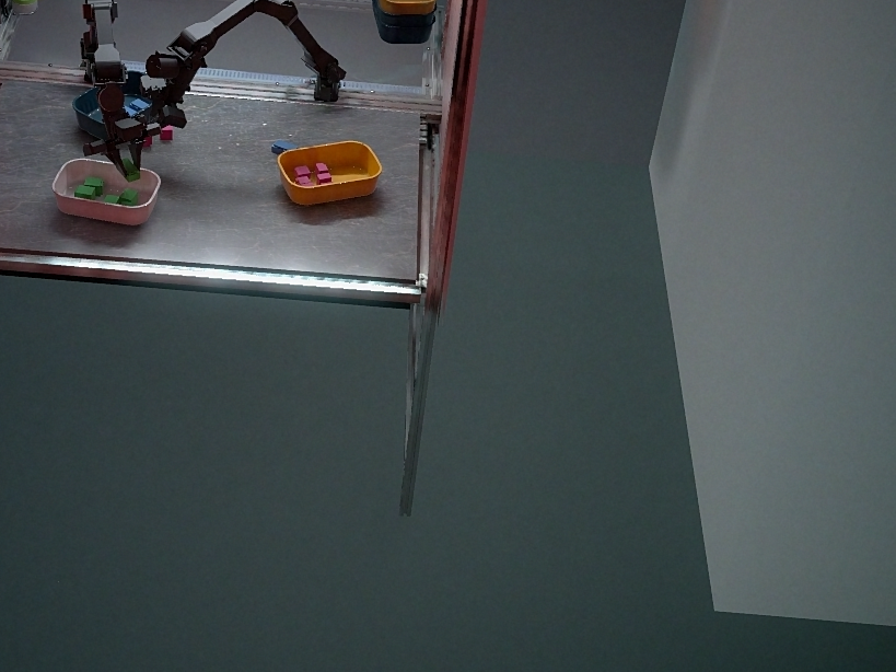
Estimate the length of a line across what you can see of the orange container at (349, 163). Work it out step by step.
True size ≈ 24.8 cm
Edges: (281, 180), (380, 164)
Apparent size = √((380 - 281)² + (180 - 164)²) = 100 px
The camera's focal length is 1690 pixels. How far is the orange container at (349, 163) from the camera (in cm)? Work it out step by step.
Distance = focal length · true size / apparent size = 1690 · 24.8 / 100 = 419.1 cm
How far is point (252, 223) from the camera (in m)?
4.058
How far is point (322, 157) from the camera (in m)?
4.227
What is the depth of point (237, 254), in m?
3.966
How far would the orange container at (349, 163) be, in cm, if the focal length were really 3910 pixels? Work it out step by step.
Distance = focal length · true size / apparent size = 3910 · 24.8 / 100 = 969.7 cm
